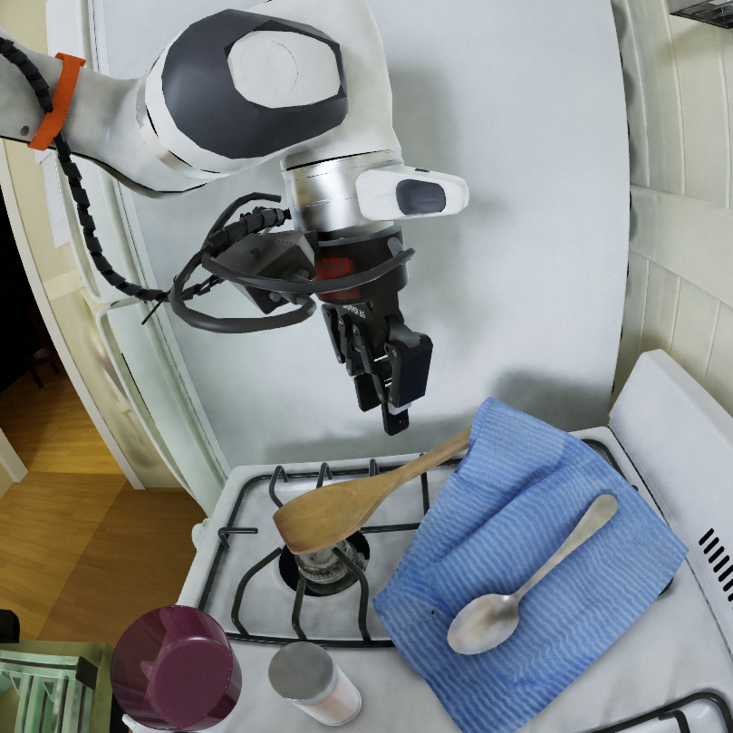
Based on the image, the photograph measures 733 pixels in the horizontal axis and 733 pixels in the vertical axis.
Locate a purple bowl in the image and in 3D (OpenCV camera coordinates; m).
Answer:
[170, 653], at (-0.185, 0.269, 0.280)

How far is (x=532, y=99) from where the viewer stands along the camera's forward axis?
350 millimetres

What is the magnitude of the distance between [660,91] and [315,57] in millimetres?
458

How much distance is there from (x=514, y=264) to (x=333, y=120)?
1.041 ft

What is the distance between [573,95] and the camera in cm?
33.9

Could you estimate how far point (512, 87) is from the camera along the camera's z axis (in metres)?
0.35

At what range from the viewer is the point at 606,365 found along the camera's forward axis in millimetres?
506

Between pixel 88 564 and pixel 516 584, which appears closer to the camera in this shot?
pixel 516 584

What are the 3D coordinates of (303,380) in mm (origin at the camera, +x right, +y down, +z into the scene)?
(-86, 19, 549)

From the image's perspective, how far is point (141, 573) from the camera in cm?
140.9

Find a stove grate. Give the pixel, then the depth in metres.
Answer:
(236, 608), 0.303 metres

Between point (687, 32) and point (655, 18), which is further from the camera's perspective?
point (655, 18)

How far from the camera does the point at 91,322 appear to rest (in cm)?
141.9

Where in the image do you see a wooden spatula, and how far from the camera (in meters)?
(310, 526), 0.370 meters

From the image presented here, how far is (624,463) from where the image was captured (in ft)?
1.30

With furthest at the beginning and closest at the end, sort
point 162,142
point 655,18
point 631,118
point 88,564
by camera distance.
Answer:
point 88,564
point 631,118
point 655,18
point 162,142

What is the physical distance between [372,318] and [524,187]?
0.27 m

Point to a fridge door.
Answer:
[168, 440]

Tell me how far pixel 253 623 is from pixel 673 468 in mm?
450

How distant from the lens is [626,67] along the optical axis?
1.202 ft

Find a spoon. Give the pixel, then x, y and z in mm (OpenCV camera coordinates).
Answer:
(486,632), at (86, 197, 243)

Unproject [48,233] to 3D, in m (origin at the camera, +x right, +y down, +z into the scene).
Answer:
(-1.310, -0.530, 1.229)
